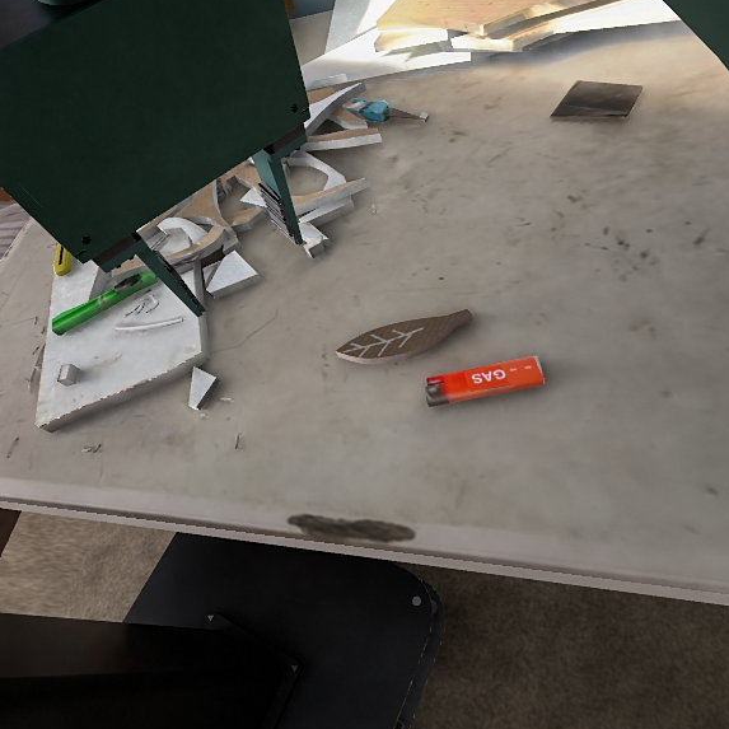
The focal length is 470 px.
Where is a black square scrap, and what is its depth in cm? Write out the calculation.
Location: (573, 106)
Endpoints: (563, 99), (637, 99)
Size in pixels = 637 - 563 = 74 px
True size ≈ 7.0 cm
Depth = focal length × true size / size in pixels = 470 × 7.0 / 74 = 44.5 cm
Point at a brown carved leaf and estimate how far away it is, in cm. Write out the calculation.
Location: (402, 336)
Endpoints: (338, 355), (452, 329)
Size in pixels = √((452 - 338)² + (355 - 329)²) = 117 px
True size ≈ 9.7 cm
Depth = focal length × true size / size in pixels = 470 × 9.7 / 117 = 39.0 cm
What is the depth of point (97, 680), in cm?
38.4
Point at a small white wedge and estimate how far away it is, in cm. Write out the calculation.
Location: (202, 389)
Endpoints: (190, 406), (207, 373)
Size in pixels = √((207 - 190)² + (406 - 373)²) = 37 px
True size ≈ 3.4 cm
Depth = focal length × true size / size in pixels = 470 × 3.4 / 37 = 43.2 cm
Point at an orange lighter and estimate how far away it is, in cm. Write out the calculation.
Location: (501, 372)
Endpoints: (425, 393), (541, 369)
Size in pixels = √((541 - 425)² + (393 - 369)²) = 118 px
True size ≈ 8.6 cm
Depth = focal length × true size / size in pixels = 470 × 8.6 / 118 = 34.3 cm
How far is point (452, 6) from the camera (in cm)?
51.6
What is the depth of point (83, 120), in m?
0.20
